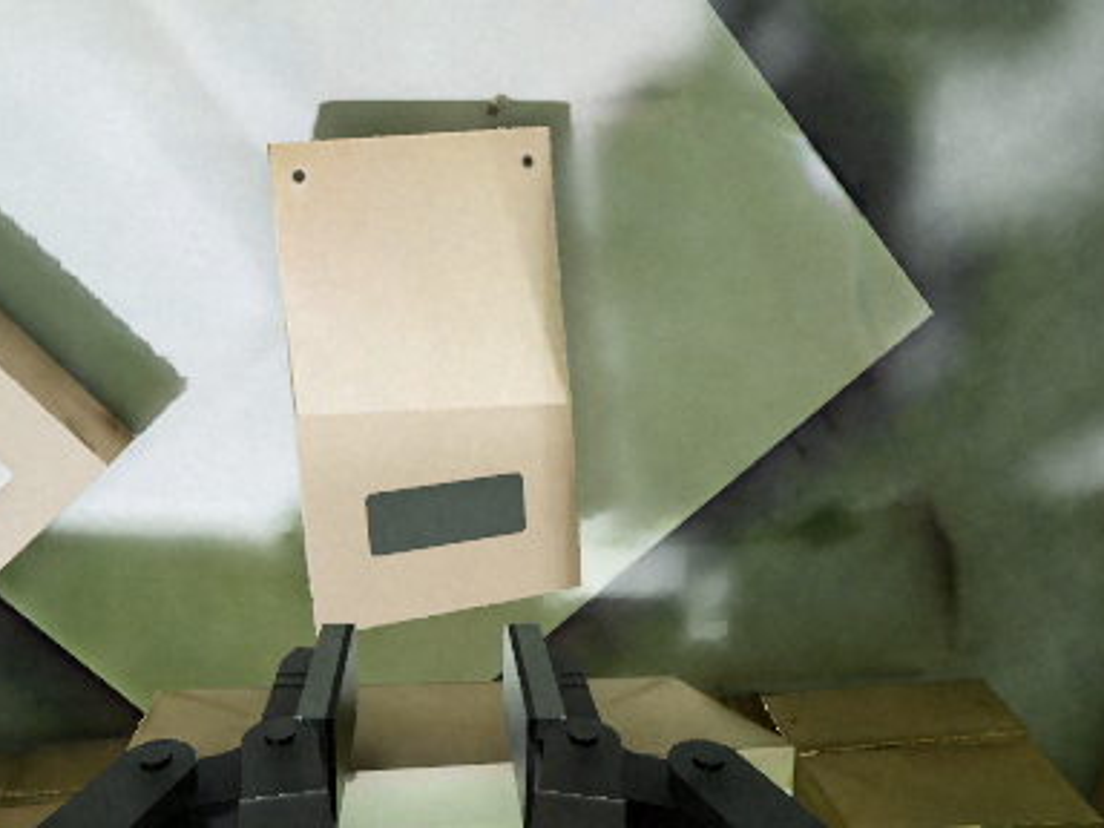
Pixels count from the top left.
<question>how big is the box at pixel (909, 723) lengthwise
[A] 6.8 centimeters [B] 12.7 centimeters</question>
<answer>B</answer>
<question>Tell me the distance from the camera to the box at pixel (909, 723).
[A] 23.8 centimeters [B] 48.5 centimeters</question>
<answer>B</answer>
